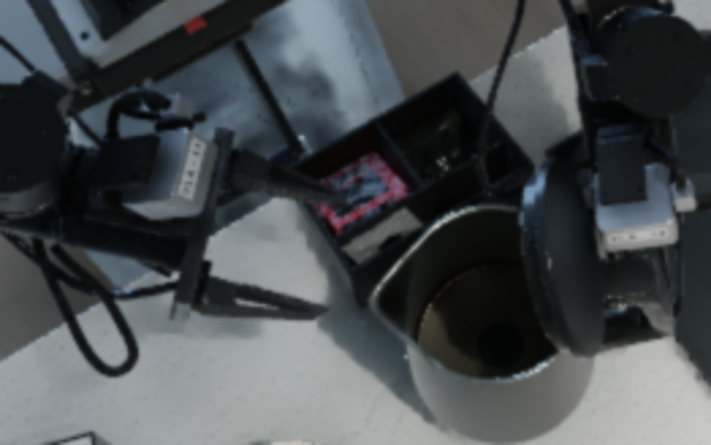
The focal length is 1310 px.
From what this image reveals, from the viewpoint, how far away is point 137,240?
0.744m

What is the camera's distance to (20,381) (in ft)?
3.447

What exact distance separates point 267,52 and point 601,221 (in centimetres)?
113.1

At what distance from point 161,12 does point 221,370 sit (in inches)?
13.52

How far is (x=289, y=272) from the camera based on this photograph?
1.058m

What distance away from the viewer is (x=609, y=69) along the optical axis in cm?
70.1

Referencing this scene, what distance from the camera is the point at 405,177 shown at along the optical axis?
1.030 metres

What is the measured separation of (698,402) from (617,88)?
1.219 ft

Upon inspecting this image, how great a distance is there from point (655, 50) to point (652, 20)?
0.054 feet

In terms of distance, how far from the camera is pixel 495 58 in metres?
2.048

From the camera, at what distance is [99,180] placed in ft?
2.275

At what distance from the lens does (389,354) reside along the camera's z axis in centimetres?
102.6

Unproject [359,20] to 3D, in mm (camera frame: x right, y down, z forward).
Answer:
(6, -280, 1810)

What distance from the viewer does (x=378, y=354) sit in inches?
40.44

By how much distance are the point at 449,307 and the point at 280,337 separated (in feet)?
0.491

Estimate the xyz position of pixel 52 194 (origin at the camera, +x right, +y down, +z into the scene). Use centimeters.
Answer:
(-15.7, -1.5, 70.1)

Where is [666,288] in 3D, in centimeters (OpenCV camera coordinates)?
(19.5, 4.2, 81.7)
